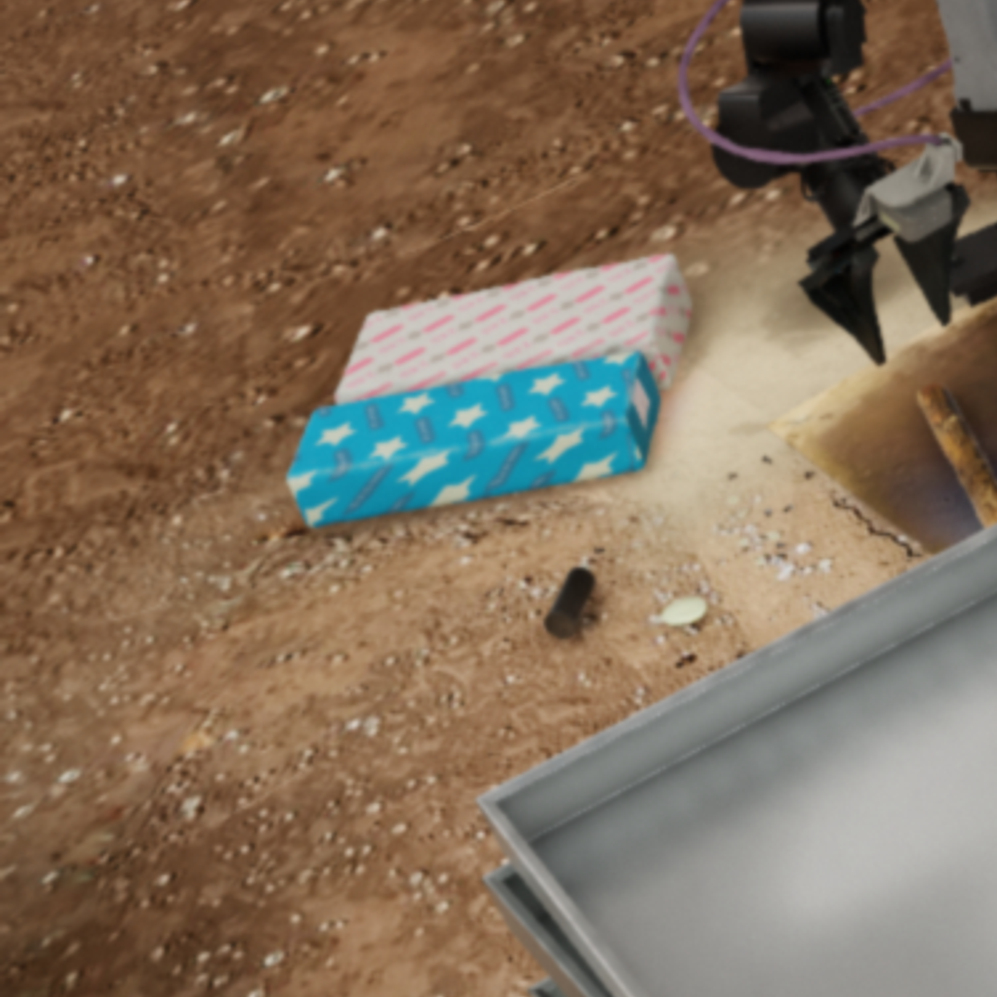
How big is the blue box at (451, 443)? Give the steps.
Real size: about 31.1 cm
Edges: (289, 473), (660, 405)
Size in pixels = sqrt((660 - 289)^2 + (473 - 405)^2) = 377 px
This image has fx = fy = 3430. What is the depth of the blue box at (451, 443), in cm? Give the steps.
Depth = focal length * real size / size in pixels = 3430 * 31.1 / 377 = 283.0 cm
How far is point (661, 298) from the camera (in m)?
2.910
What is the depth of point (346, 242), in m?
3.331
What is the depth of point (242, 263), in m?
3.354
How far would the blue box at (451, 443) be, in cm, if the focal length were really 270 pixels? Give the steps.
Depth = focal length * real size / size in pixels = 270 * 31.1 / 377 = 22.3 cm
